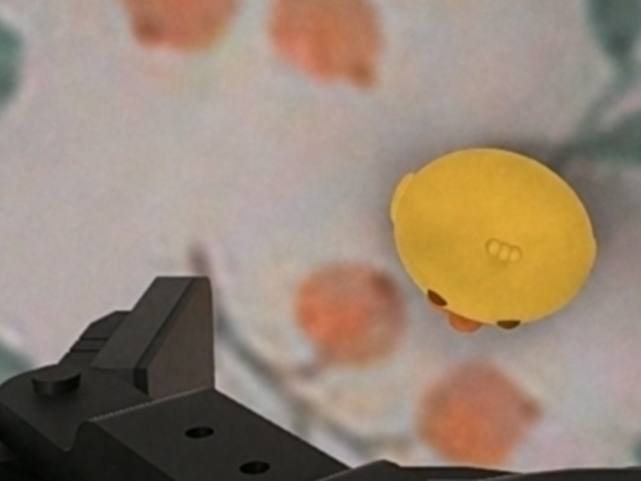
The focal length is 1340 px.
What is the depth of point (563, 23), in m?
0.25
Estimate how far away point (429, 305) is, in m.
0.26
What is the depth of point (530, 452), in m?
0.27
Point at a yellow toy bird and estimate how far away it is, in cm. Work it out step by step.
Pixel: (484, 224)
Edges: (452, 153), (535, 319)
Size in the image = √((535 - 452)² + (319 - 153)²) = 186 px
Actual size ≈ 3.2 cm
Distance = focal length · actual size / size in the image = 1340 · 3.2 / 186 = 23.1 cm
